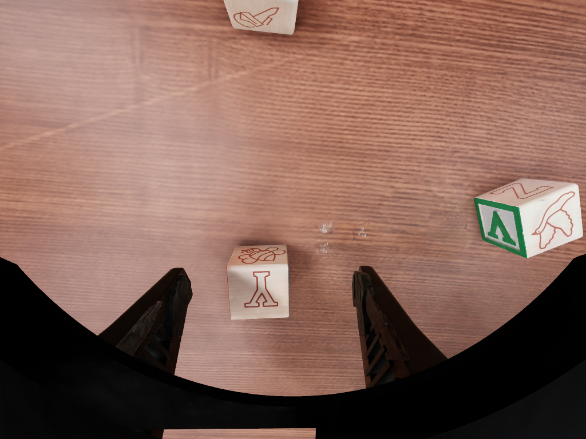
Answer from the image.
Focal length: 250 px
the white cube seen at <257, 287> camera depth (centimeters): 12.3
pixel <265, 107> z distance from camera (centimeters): 13.1
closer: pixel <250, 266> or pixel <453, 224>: pixel <250, 266>
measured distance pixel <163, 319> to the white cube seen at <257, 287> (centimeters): 4.5
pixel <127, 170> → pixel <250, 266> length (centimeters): 8.5
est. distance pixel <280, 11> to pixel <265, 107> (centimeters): 4.0
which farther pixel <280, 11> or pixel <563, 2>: pixel <563, 2>
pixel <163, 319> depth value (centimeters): 8.7
